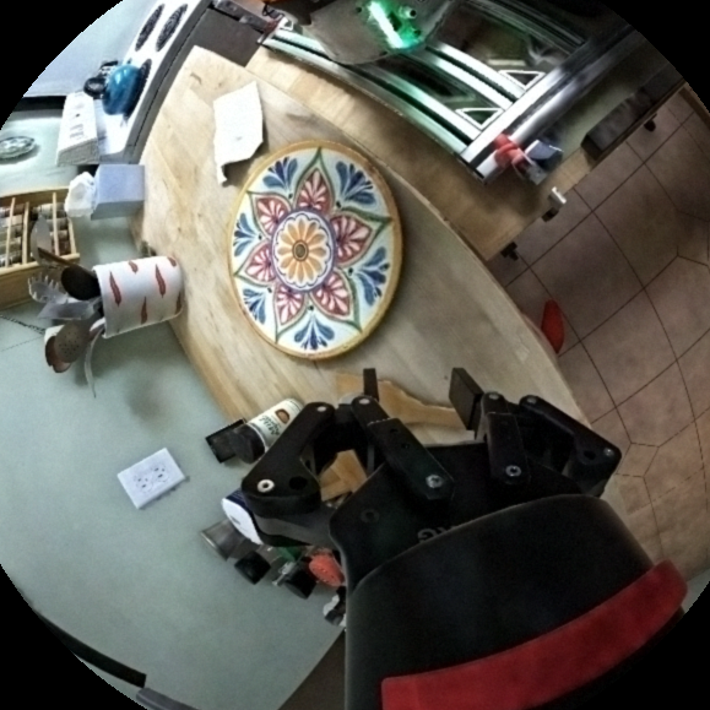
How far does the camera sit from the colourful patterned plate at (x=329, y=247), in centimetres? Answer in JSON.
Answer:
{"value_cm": 30.8}
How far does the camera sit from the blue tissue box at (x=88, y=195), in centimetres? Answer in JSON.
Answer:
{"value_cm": 41.1}
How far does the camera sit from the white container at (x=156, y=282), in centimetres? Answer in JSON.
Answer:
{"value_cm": 43.8}
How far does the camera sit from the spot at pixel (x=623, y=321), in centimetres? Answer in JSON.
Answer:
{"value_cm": 78.3}
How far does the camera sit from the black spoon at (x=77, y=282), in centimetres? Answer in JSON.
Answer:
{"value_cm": 29.1}
